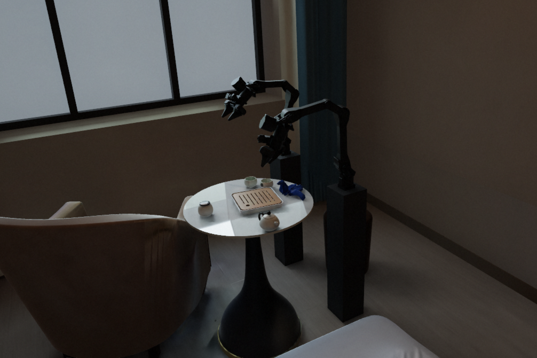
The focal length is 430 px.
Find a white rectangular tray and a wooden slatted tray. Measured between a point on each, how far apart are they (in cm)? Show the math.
White rectangular tray: at (254, 210), depth ~ 186.8 cm
Wooden slatted tray: at (251, 204), depth ~ 190.4 cm
Difference across the image ~ 2.4 cm
Depth difference = 190.4 - 186.8 = 3.6 cm
Distance = sqrt(difference across the image**2 + depth difference**2) = sqrt(2.4**2 + 3.6**2) = 4.3 cm
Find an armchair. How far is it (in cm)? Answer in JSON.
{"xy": [80, 278], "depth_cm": 169.3}
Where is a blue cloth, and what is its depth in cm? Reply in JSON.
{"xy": [295, 188], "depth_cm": 205.9}
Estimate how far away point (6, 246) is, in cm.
164.7
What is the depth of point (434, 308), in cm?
233.8
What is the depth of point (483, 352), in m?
2.035
